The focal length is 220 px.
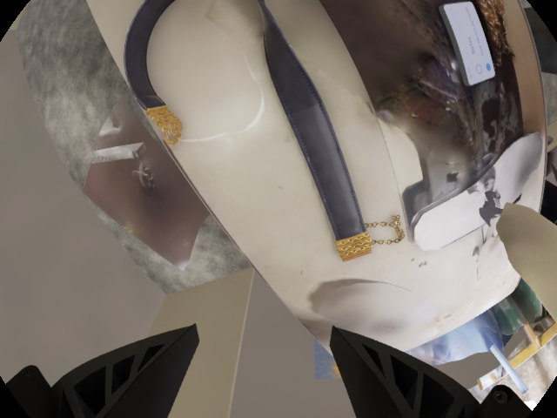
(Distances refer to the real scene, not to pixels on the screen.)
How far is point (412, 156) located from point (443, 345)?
0.523m

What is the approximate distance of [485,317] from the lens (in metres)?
0.351

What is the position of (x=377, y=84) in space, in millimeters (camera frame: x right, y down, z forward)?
(85, -106, 159)

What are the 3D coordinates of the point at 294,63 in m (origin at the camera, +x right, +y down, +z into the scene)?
(0.012, -0.106, 0.139)

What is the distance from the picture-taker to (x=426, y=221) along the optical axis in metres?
0.215

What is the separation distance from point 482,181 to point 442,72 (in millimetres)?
137

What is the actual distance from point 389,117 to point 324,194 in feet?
0.312

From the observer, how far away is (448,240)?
227 millimetres

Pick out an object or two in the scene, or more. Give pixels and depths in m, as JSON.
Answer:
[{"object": "white insole", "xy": [441, 225], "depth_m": 0.216}, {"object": "dark navy strap", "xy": [288, 89], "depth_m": 0.159}, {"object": "mobile phone", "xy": [471, 65], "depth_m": 0.125}]

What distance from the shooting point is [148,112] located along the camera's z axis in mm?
148

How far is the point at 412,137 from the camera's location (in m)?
0.178

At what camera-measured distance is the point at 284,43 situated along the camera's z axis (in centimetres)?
12.8

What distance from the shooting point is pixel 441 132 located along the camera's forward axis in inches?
6.75

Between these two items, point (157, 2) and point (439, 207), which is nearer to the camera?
point (157, 2)

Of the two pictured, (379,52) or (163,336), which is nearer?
(163,336)

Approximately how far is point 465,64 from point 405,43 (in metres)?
0.067

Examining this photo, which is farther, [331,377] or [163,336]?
[331,377]

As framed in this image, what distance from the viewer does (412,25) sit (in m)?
0.125
